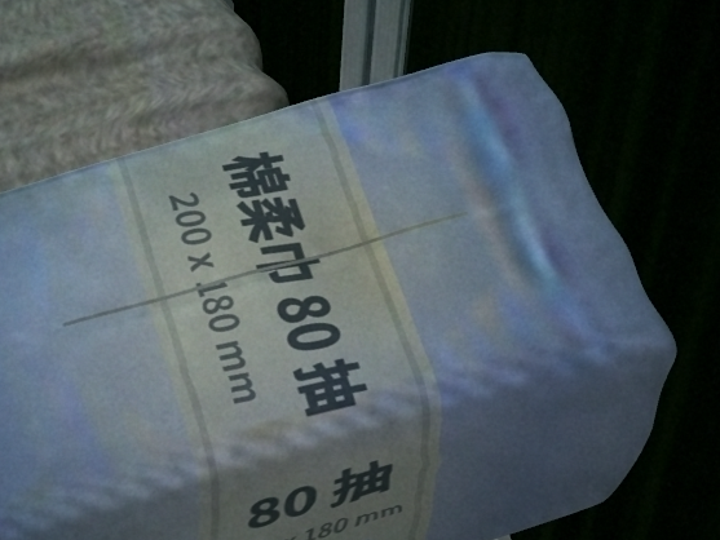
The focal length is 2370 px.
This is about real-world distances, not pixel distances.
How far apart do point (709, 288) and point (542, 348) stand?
1.465 feet

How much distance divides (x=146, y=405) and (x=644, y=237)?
0.545 meters

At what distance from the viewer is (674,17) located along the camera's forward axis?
1004mm

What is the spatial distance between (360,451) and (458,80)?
0.125 m

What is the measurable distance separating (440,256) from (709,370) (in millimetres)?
460

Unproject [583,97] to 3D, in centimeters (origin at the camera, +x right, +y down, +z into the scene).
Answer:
(10.6, -8.2, 113.0)

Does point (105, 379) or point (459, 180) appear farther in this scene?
point (459, 180)

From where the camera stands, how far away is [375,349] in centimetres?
60.3

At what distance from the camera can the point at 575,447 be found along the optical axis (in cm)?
63.5

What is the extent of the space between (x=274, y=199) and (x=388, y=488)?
84 millimetres

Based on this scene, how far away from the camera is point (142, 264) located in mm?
616

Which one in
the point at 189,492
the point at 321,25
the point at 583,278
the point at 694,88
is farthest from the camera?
the point at 321,25

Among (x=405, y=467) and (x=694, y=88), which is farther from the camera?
(x=694, y=88)

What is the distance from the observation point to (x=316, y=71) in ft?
5.051

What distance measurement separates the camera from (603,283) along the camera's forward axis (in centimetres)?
62.3

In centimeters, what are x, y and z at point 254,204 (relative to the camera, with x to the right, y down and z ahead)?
(-2.8, -1.7, 63.2)

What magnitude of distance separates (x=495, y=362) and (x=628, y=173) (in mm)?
508

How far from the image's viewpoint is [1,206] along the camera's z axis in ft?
2.058

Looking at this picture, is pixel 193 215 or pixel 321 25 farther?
pixel 321 25

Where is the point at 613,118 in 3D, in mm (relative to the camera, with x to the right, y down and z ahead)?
(117, -70, 1097)

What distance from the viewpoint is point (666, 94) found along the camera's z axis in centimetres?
103.2

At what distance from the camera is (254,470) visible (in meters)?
0.585

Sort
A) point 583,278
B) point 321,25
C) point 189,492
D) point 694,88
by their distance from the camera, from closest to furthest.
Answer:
point 189,492 < point 583,278 < point 694,88 < point 321,25
